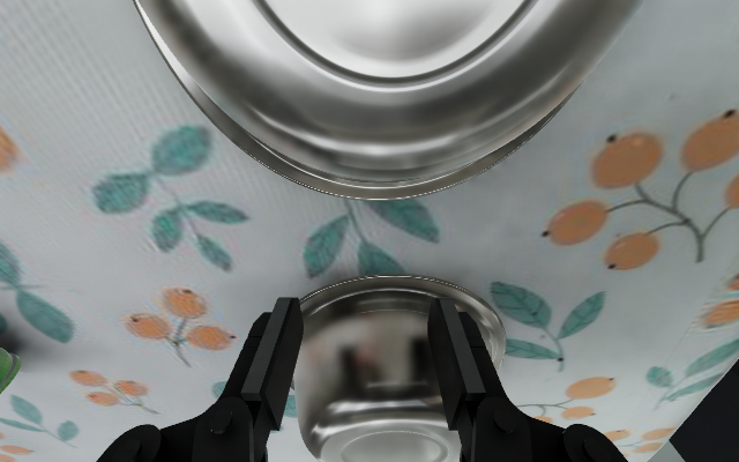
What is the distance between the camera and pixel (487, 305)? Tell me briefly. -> Roughly 13.3 cm from the viewpoint.
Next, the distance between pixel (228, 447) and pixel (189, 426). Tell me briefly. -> About 1.6 cm apart.
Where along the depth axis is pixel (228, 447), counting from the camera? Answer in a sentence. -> It's about 6.3 cm away.
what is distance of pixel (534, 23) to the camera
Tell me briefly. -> Around 4.0 cm.
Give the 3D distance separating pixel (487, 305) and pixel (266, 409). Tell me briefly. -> 10.3 cm
